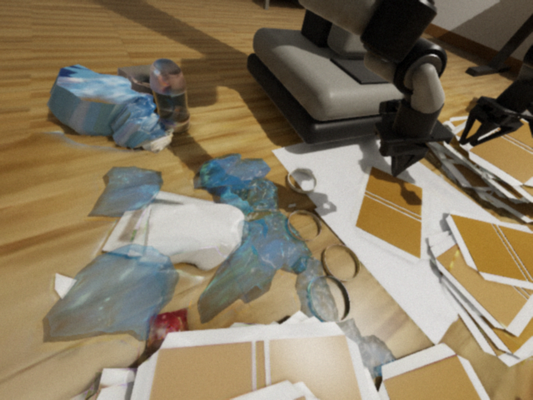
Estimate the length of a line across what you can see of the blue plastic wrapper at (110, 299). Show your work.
Actual size: about 12.6 cm
Edges: (110, 250), (111, 334)
Apparent size = sqrt((111 - 110)^2 + (334 - 250)^2) = 84 px
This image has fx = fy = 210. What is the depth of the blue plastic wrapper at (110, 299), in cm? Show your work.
Depth = focal length * actual size / apparent size = 210 * 12.6 / 84 = 31.5 cm
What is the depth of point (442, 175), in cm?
71.1
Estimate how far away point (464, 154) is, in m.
0.685
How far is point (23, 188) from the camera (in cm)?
43.3
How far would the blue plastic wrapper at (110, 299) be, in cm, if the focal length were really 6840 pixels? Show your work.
Depth = focal length * actual size / apparent size = 6840 * 12.6 / 84 = 1026.0 cm
